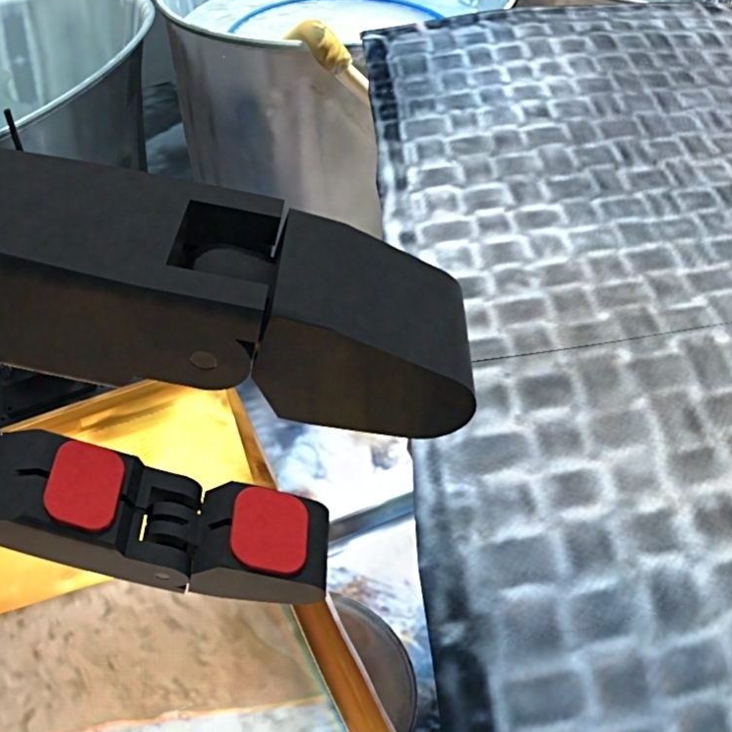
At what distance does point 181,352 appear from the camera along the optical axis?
0.453 ft

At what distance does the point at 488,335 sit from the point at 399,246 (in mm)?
78

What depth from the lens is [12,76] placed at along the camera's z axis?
4.601 ft

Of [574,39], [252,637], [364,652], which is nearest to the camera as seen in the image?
[574,39]

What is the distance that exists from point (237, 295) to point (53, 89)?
1.689 m

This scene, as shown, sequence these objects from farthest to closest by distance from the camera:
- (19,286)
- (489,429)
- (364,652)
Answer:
(364,652) → (489,429) → (19,286)

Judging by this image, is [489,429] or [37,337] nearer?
[37,337]

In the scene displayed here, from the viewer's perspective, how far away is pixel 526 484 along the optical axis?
0.224m

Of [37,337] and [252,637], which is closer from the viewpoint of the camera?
[37,337]

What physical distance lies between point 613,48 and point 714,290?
221 millimetres

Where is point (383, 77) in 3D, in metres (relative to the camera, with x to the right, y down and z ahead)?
(0.010, -0.192, 0.408)

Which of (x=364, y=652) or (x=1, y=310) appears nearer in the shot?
(x=1, y=310)

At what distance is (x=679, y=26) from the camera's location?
0.400m

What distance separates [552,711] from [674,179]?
287mm

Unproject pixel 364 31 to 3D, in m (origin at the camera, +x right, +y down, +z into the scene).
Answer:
(-0.003, -0.244, 0.436)

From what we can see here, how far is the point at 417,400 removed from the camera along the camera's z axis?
0.499ft

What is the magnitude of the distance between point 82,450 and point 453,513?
13.9 cm

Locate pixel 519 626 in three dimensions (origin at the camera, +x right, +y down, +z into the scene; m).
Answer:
(0.047, 0.081, 0.189)

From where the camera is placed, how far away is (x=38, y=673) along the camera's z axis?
1.642ft

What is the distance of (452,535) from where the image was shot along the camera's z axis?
0.215 m

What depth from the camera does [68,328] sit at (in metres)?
0.133

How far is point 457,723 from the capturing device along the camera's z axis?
0.175 m

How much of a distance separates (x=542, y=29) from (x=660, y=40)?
8.6 centimetres
